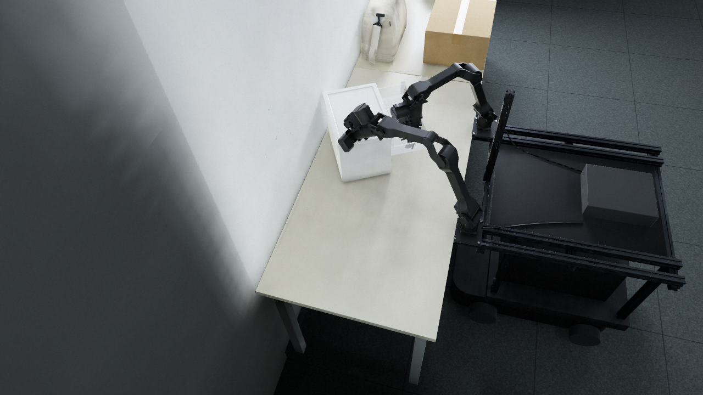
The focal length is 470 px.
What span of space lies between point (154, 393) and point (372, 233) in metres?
0.98

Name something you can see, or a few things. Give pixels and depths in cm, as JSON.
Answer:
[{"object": "bag", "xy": [377, 43], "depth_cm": 248.3}]

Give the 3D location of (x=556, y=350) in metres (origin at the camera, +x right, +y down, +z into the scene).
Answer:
(1.019, 0.762, 2.317)

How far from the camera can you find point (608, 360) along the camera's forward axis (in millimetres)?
2275

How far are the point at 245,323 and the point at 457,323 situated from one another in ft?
3.90

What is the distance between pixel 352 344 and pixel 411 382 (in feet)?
1.13

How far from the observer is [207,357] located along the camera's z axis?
1.49 metres

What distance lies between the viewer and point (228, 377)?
168.4cm

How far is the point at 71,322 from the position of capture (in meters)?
0.89

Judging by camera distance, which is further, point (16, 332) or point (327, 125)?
point (327, 125)

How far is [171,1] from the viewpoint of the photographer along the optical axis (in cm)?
99.6

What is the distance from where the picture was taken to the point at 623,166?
2.06 meters

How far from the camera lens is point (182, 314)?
128.3cm

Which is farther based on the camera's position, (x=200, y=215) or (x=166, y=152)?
(x=200, y=215)

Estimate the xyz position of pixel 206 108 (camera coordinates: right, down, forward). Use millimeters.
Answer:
(-376, -232, 1210)

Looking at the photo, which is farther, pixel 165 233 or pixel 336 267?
pixel 336 267

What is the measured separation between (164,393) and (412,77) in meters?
1.90

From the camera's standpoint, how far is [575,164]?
2079mm
